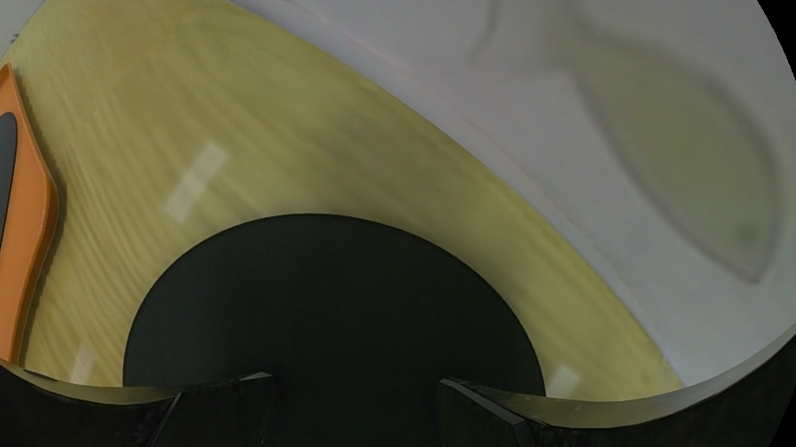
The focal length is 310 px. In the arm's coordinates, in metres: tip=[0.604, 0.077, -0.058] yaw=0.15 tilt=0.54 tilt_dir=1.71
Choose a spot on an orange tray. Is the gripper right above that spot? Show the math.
Orange tray: at (35, 220)
Going straight down, the gripper lands at: (353, 369)
Gap right in the image ≈ -0.194 m
Gap up in the image ≈ 0.053 m
Image right, in the arm's axes = (cos(yaw), sin(yaw)) = (cos(0.15), sin(0.15)) = (0.989, 0.149)
Image up, in the arm's axes = (-sin(yaw), cos(yaw)) = (-0.149, 0.989)
Move = gap right · image right + gap up · image up = -0.194 · (0.989, 0.149) + 0.053 · (-0.149, 0.989) = (-0.200, 0.024) m
Goal = tip + move = (0.604, 0.077) + (-0.200, 0.024) = (0.404, 0.101) m
Length of the move = √((-0.200)² + 0.024²) = 0.201 m
Lined up (within 0.02 m)? 0.201 ≥ 0.02, so no
